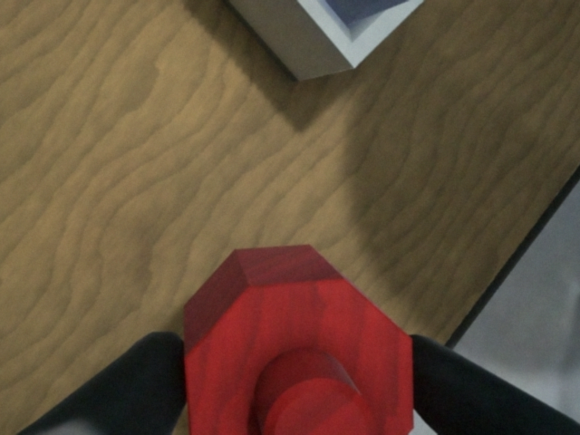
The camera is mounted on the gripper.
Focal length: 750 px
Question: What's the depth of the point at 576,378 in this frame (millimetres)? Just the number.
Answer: 227

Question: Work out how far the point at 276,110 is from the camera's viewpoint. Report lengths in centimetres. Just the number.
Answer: 19.4

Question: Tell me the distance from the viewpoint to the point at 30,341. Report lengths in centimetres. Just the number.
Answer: 18.4

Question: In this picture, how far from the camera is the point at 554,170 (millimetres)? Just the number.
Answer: 217

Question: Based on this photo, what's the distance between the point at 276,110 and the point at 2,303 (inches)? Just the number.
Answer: 3.3

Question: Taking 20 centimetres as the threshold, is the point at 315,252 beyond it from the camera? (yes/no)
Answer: No

